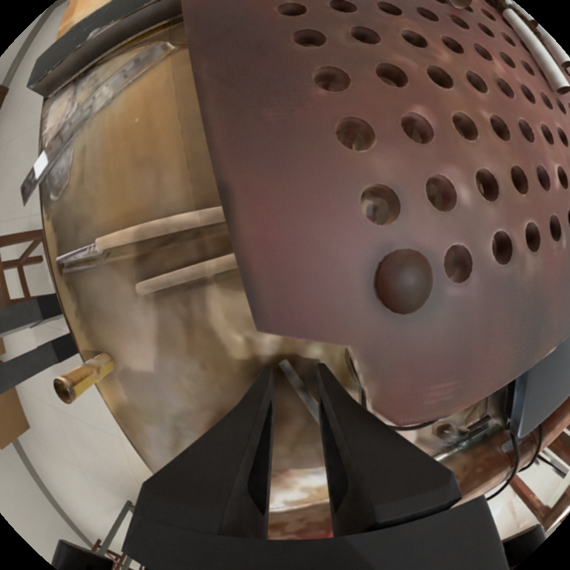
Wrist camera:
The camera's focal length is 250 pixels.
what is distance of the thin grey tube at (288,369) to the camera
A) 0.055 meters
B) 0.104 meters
B

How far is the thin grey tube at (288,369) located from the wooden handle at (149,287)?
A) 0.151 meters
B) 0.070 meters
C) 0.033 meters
B

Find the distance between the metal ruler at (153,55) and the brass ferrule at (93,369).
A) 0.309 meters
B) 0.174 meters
B

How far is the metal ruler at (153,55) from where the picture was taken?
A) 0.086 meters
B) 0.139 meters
A

